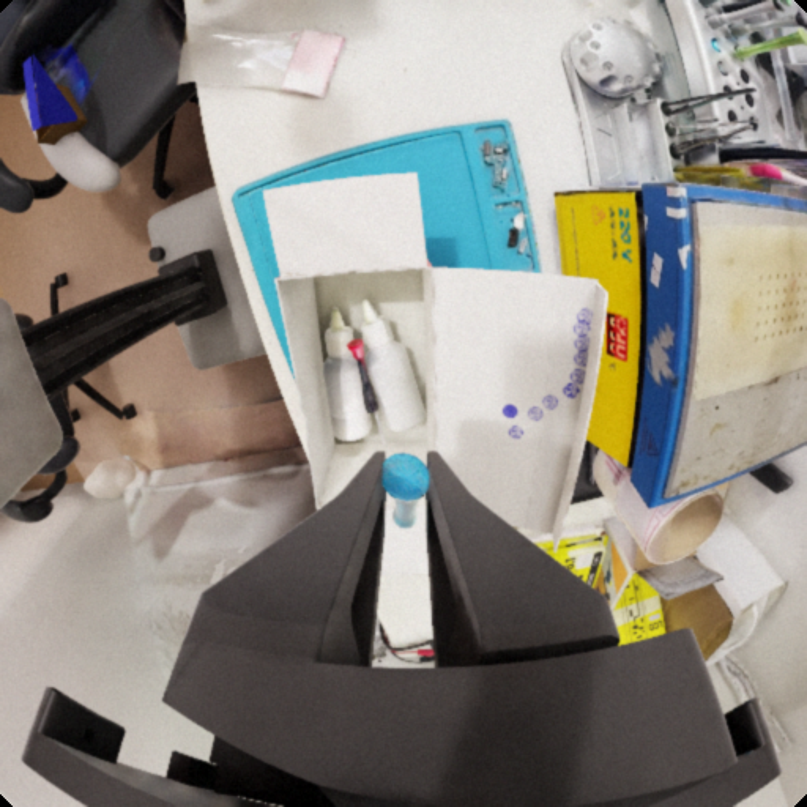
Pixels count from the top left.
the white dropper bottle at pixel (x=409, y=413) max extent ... 7.1 centimeters.
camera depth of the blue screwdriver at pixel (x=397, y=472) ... 10.0 centimeters.
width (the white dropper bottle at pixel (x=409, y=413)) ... 3.4 centimeters.
